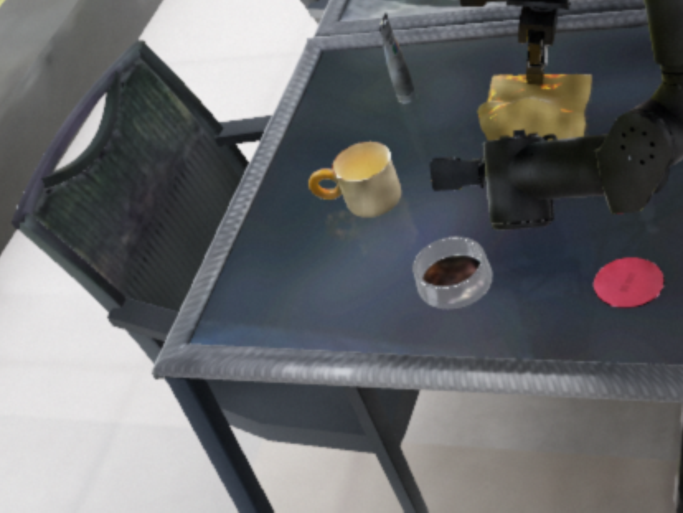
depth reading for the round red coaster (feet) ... 5.5
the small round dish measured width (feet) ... 0.4
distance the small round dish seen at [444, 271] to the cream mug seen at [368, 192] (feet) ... 0.6
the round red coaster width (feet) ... 0.3
